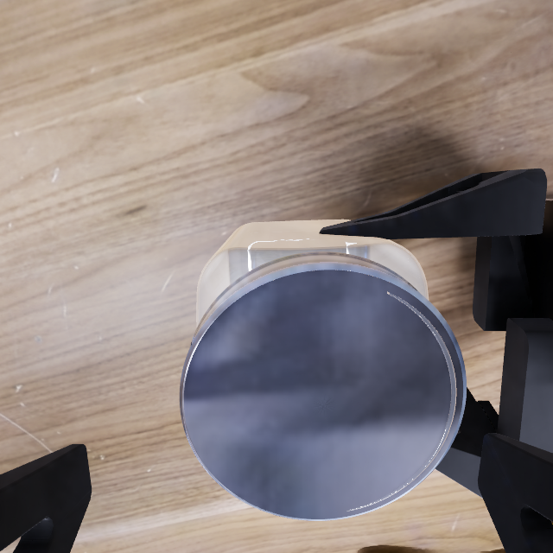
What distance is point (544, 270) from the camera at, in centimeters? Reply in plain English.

Point (544, 270) sits about 16.5 cm away.

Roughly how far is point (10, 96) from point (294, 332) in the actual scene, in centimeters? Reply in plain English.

It comes to 22.0 cm.

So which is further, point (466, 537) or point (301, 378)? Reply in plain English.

The more distant is point (466, 537).

